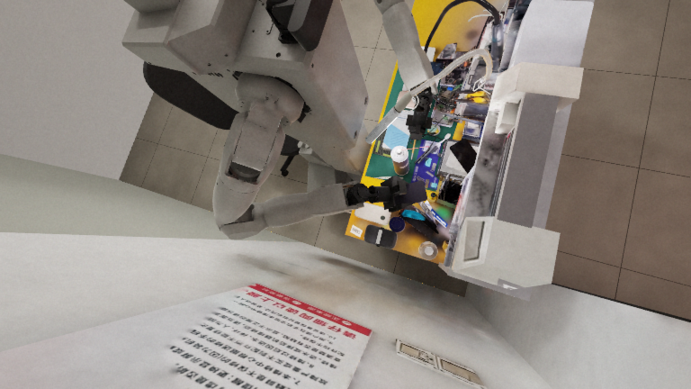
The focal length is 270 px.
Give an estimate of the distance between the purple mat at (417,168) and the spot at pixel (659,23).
About 2.002 metres.

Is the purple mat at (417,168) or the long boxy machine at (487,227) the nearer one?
The long boxy machine.

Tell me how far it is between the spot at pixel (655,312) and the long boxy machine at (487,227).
About 0.274 metres.

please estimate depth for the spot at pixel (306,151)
About 1.424 metres.

